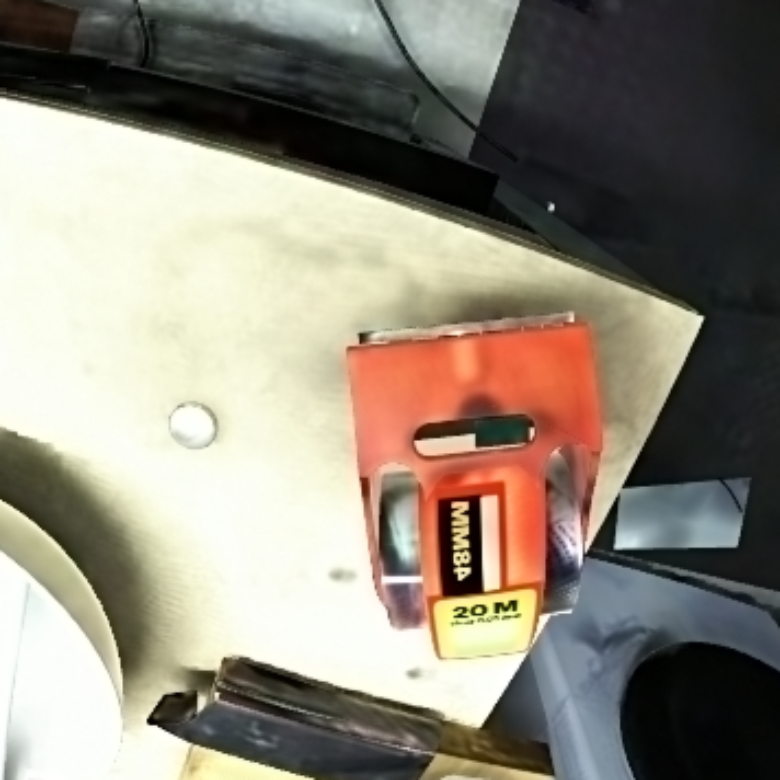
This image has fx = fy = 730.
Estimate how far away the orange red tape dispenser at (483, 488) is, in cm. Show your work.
Physical size ≈ 5.7 cm
Edges: (361, 501), (595, 477)
Size in pixels = √((595 − 361)² + (501 − 477)²) = 235 px
Depth = focal length × physical size / size in pixels = 730 × 5.7 / 235 = 17.7 cm
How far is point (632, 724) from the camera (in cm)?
85.4
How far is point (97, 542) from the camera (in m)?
0.240
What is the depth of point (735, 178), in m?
1.051
